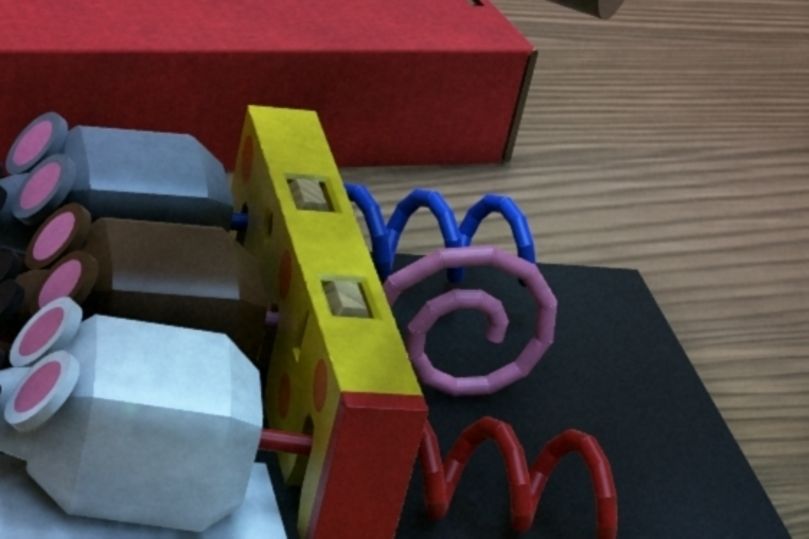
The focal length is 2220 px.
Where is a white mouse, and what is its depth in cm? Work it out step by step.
Pixel: (123, 388)
Edge pixels: (81, 515), (127, 320)
Size in pixels = √((127 − 81)² + (515 − 320)²) = 200 px
True size ≈ 4.8 cm
Distance from the camera = focal length × true size ÷ size in pixels = 2220 × 4.8 ÷ 200 = 53.3 cm
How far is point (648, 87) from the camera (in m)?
0.82
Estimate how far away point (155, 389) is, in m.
0.51
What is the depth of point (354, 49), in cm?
69.5
